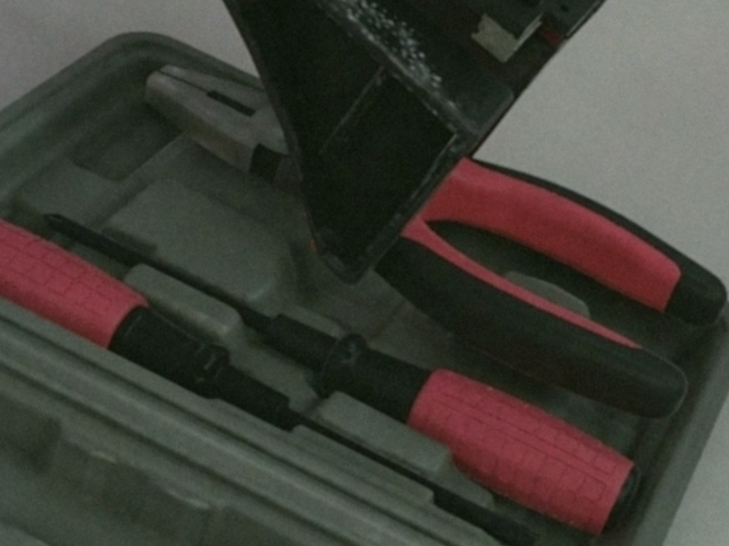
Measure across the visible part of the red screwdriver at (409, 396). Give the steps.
True size ≈ 16.3 cm
Edges: (44, 213), (629, 506)
Size in pixels = √((629 - 44)² + (506 - 213)²) = 654 px
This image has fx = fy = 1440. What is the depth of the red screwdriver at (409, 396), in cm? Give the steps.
Distance = focal length × true size / size in pixels = 1440 × 16.3 / 654 = 35.9 cm
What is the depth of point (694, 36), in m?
0.564
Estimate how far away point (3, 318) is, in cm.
32.3
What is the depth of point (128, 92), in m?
0.416
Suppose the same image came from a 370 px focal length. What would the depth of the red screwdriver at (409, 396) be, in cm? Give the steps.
Distance = focal length × true size / size in pixels = 370 × 16.3 / 654 = 9.2 cm
